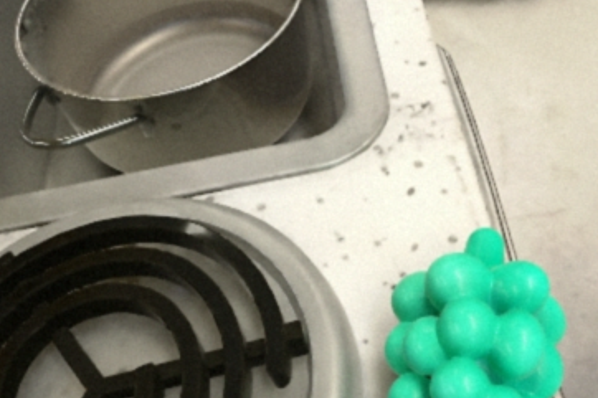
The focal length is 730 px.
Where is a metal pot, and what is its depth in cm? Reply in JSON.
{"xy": [228, 30], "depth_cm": 39.7}
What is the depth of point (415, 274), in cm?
17.6
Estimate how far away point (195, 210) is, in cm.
22.2
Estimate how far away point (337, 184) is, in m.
0.237
